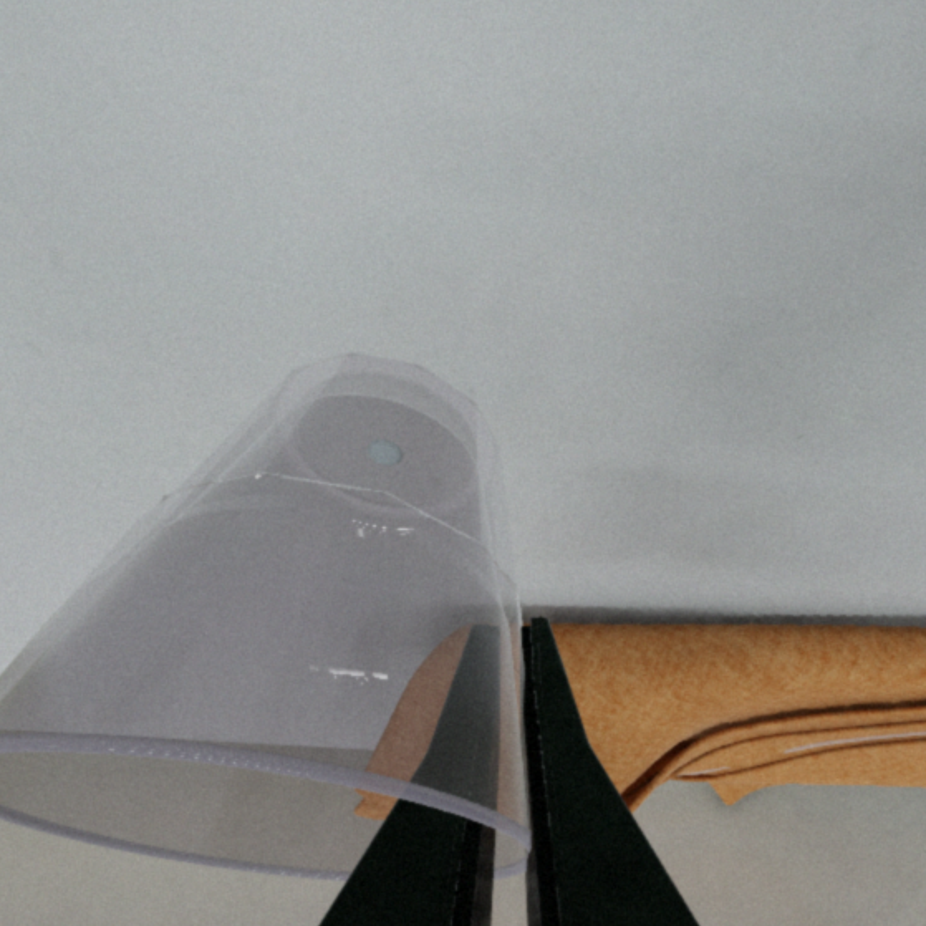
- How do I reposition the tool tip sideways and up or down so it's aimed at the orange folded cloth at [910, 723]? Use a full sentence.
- Lining up the fingers on the orange folded cloth at [910, 723] means moving them 19.6 centimetres to the right and 15.0 centimetres down.
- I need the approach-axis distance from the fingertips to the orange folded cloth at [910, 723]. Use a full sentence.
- The fingertips would draw even with the orange folded cloth at [910, 723] after a forward move of 10.8 centimetres.
